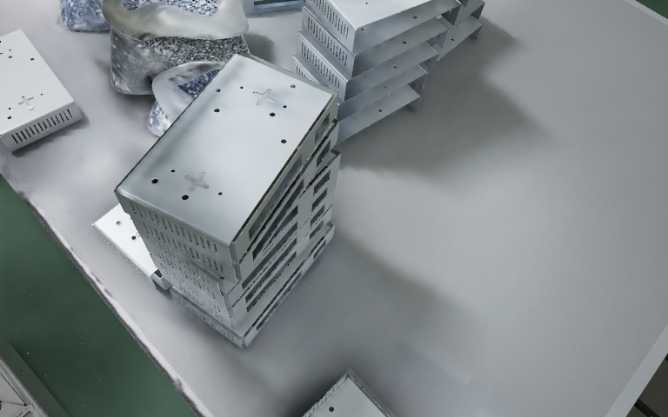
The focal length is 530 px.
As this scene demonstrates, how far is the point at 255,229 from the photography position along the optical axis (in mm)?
343

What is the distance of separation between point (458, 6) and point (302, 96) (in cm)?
25.3

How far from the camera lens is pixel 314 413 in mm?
424

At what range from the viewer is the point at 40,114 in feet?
1.818

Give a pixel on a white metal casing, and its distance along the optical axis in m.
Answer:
[19,87], 0.570 m

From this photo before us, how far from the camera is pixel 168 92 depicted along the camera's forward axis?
0.568 m

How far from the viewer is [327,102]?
368 mm

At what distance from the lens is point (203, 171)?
0.330 metres

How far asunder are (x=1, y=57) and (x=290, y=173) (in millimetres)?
427

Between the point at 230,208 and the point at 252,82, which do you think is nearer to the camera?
the point at 230,208

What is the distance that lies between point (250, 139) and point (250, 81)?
0.168ft

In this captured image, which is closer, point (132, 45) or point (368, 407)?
point (368, 407)

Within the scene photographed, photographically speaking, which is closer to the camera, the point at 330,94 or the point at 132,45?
the point at 330,94

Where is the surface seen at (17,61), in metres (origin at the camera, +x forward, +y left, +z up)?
(0.589, 0.348, 0.162)

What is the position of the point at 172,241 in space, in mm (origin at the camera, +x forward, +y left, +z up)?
(349, 105, -22)

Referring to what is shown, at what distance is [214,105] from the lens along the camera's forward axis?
0.358 meters

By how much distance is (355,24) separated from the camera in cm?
46.0

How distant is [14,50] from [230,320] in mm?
411
